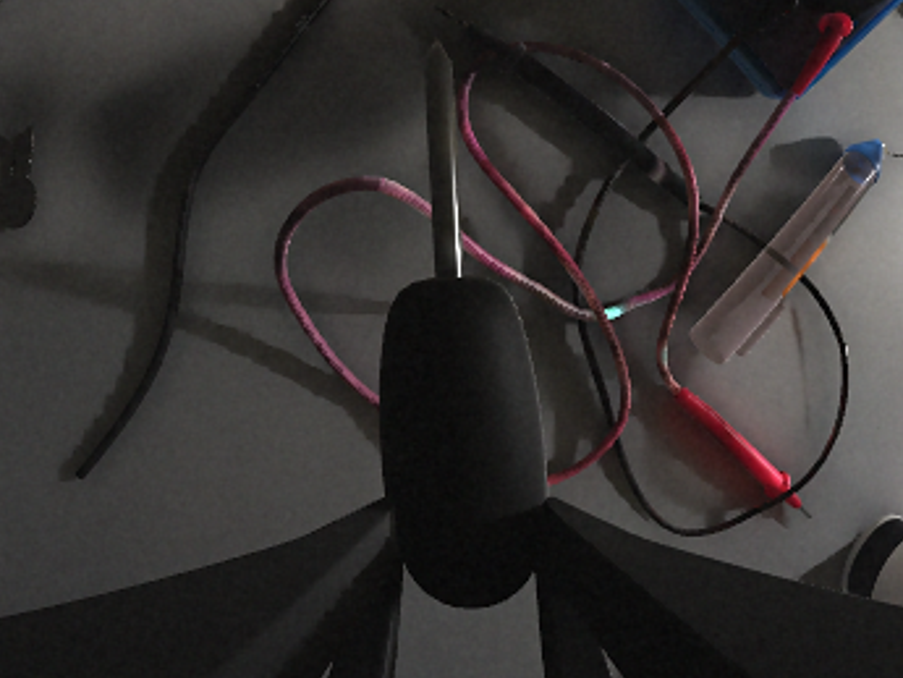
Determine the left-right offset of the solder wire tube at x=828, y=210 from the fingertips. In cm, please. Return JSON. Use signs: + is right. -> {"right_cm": 14.3}
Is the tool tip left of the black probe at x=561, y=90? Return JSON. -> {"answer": true}
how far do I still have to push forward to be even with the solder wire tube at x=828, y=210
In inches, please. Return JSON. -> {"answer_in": 4.6}
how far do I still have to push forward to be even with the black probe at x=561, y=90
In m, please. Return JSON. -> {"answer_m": 0.115}
